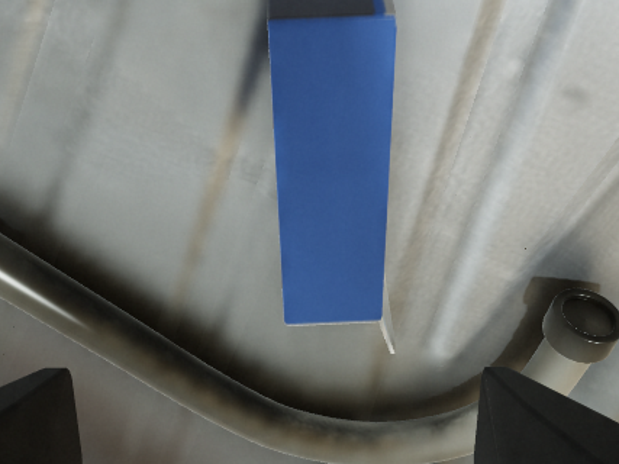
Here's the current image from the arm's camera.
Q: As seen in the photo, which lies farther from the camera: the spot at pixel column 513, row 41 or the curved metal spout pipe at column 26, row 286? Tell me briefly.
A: The more distant is the curved metal spout pipe at column 26, row 286.
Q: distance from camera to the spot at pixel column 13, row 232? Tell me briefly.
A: 0.208m.
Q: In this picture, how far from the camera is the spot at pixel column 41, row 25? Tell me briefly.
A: Somewhere near 0.172m.
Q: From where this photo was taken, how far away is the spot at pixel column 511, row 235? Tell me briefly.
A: The depth is 0.204m.
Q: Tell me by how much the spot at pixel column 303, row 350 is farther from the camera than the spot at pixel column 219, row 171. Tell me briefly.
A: Around 0.038m deeper.
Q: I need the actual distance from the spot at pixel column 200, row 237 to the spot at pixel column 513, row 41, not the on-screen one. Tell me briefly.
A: Roughly 0.085m in a straight line.
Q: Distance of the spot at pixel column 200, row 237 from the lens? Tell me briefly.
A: It's roughly 0.208m from the lens.
